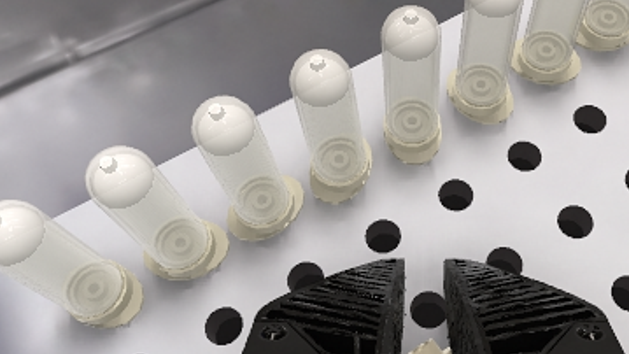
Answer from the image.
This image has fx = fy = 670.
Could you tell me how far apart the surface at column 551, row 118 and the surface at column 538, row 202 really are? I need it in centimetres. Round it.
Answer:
3 cm.
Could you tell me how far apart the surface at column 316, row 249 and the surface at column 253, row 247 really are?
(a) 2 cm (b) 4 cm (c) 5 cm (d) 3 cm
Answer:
(a) 2 cm
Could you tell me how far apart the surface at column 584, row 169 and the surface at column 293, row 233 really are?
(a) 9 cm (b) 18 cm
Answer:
(a) 9 cm
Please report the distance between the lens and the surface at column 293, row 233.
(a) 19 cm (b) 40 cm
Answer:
(a) 19 cm
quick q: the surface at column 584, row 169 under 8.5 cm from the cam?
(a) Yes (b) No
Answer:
(b) No
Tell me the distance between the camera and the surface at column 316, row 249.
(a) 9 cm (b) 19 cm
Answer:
(b) 19 cm
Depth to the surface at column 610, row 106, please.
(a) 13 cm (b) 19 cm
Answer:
(b) 19 cm
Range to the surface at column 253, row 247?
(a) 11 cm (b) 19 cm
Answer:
(b) 19 cm
